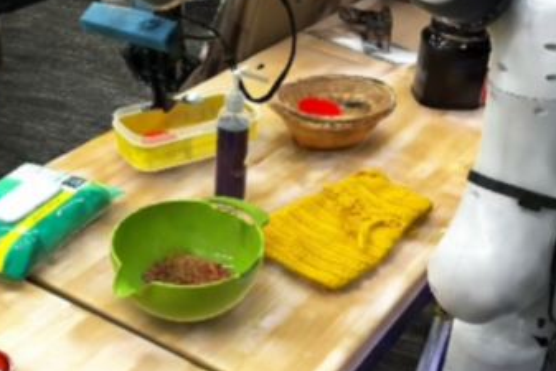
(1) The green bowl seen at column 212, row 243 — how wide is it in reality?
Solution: approx. 0.18 metres
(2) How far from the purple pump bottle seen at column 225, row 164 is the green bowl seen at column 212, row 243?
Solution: approx. 0.15 metres
